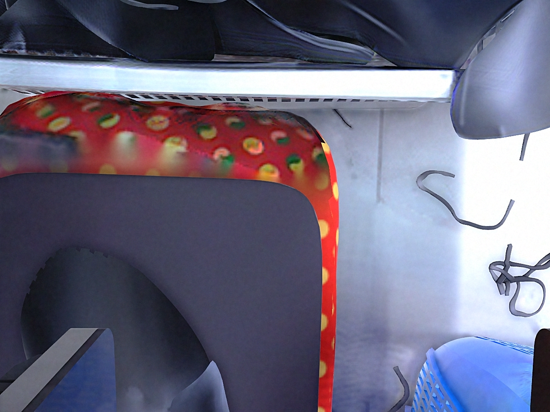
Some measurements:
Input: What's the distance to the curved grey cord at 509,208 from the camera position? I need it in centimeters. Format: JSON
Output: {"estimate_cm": 59.2}
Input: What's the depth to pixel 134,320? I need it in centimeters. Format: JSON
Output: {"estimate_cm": 35.9}
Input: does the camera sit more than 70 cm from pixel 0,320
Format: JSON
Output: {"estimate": false}
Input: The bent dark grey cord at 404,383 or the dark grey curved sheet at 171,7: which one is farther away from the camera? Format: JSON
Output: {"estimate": "bent dark grey cord"}
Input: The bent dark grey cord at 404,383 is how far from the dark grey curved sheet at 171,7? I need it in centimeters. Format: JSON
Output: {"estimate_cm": 46.4}
